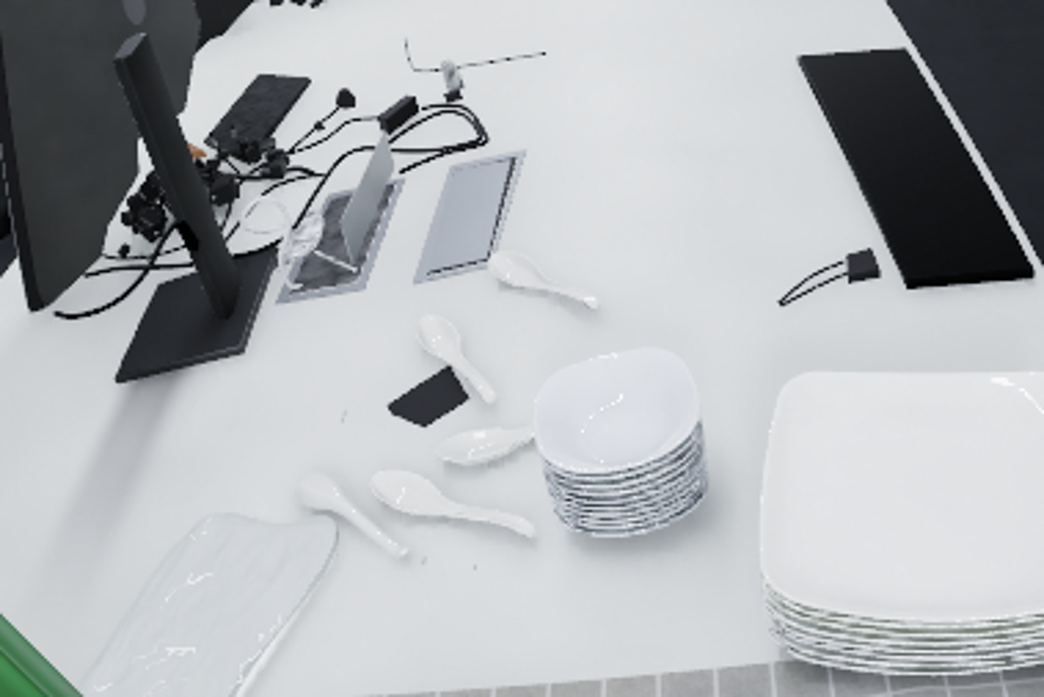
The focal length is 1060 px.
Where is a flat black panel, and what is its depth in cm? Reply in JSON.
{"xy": [910, 210], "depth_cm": 109.1}
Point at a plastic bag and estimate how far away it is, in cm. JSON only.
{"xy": [221, 566], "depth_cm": 83.5}
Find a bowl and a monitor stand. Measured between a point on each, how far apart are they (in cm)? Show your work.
Bowl: pixel (651, 403), depth ~ 81.8 cm
Monitor stand: pixel (191, 301), depth ~ 118.2 cm
Offset in the image plane ~ 56.5 cm
Depth offset = 118.2 - 81.8 = 36.4 cm
Distance = sqrt(offset in the image plane**2 + depth offset**2) = sqrt(56.5**2 + 36.4**2) = 67.2 cm
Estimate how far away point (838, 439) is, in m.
0.771
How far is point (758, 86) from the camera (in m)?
1.417
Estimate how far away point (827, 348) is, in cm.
95.6
